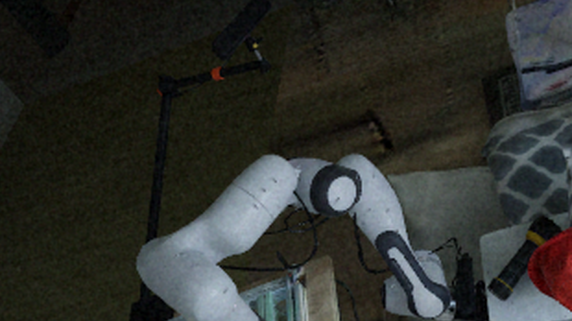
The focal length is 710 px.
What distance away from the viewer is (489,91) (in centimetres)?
316.0

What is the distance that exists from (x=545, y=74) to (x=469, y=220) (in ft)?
2.996

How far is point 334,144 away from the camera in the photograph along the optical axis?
3420 millimetres

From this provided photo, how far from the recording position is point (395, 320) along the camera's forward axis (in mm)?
2521

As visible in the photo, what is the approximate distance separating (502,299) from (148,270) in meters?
0.757

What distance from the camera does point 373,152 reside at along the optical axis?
3.248m

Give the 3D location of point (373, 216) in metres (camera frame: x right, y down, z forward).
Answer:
(0.188, 0.120, 1.498)

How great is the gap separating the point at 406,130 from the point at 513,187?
4.963 ft

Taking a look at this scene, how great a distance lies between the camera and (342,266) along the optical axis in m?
2.833

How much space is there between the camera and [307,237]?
120.17 inches

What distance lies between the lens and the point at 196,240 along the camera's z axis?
134.6cm

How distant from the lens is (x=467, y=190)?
1870mm

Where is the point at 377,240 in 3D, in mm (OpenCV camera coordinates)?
(197, 173, 1504)

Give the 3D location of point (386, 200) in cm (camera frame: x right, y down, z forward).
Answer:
(21.5, 8.5, 149.8)

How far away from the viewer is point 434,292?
1532 mm

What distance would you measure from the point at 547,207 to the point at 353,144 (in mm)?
1679
